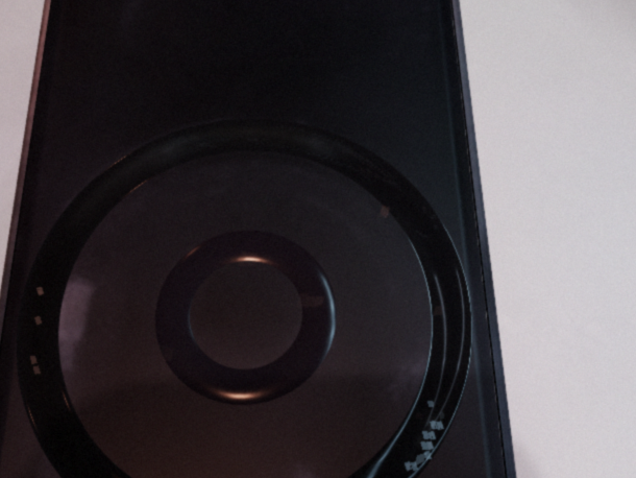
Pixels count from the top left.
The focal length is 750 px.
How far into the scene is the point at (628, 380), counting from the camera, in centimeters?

21.7 cm from the camera.

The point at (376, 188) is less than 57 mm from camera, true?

No.

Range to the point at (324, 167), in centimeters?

Close to 11.0 cm.

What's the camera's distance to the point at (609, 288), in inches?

The point at (609, 288) sits about 8.9 in away.

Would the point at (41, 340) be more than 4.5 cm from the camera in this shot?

Yes.

